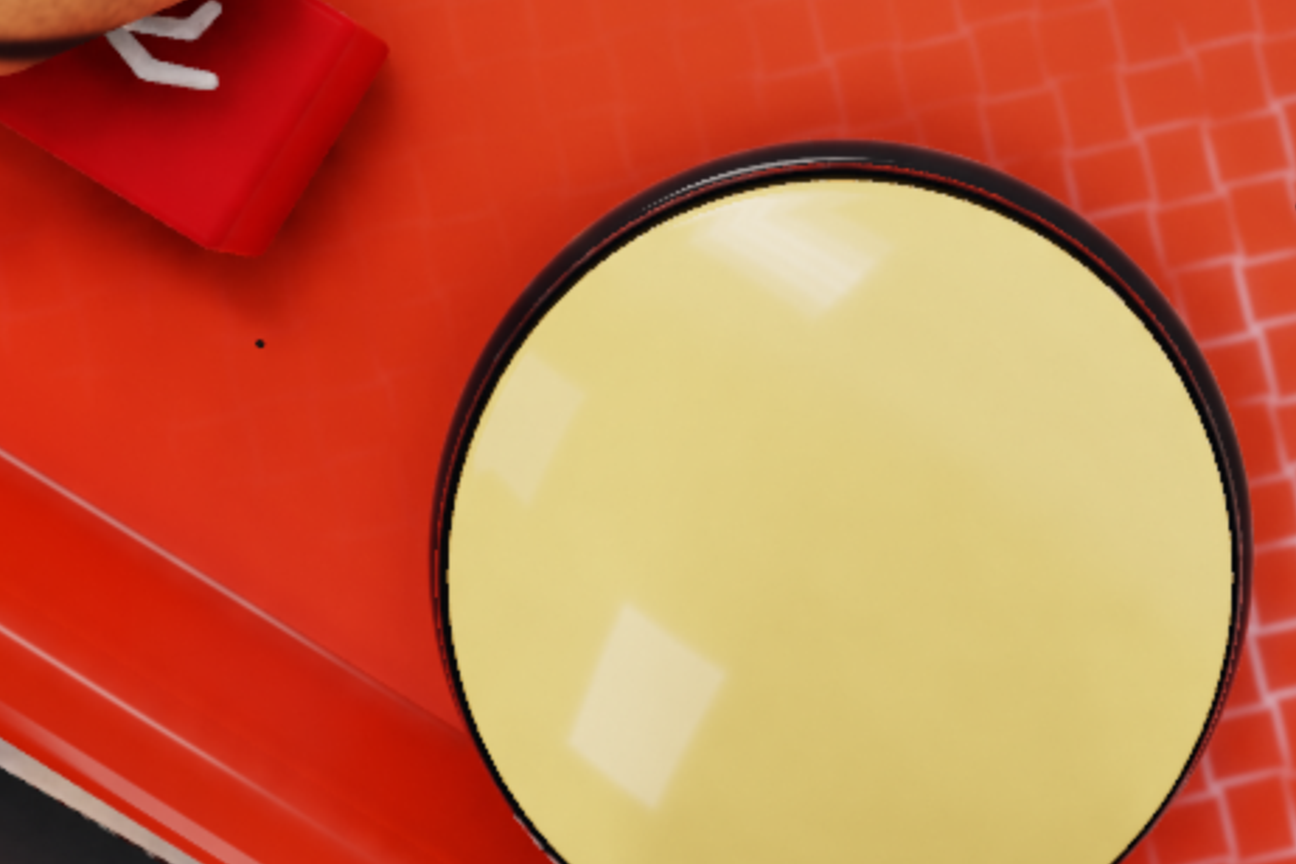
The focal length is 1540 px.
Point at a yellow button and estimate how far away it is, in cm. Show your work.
Position in the image: (834, 669)
Edge pixels: (544, 852), (1135, 261)
Size in the image = sqrt((1135 - 544)^2 + (852 - 261)^2) = 836 px
True size: about 7.5 cm
Distance = focal length * true size / size in the image = 1540 * 7.5 / 836 = 13.8 cm
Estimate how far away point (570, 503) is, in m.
0.14
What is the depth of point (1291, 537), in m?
0.17
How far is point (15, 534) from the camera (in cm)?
16.8
